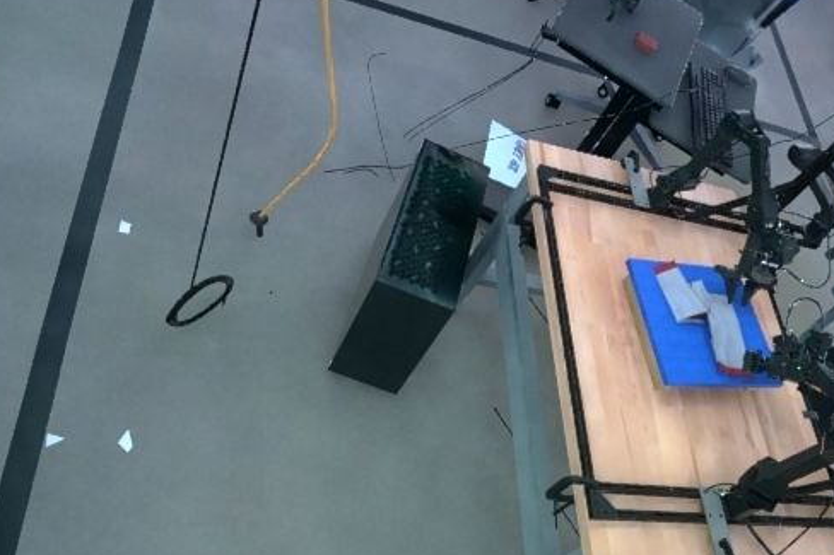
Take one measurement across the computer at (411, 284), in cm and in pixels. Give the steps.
Real size ≈ 79.0 cm
Edges: (374, 387), (459, 153)
Size in pixels = sqrt((459 - 374)^2 + (387 - 153)^2) = 249 px
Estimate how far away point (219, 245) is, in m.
2.67
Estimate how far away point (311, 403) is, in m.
2.49
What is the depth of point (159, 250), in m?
2.57
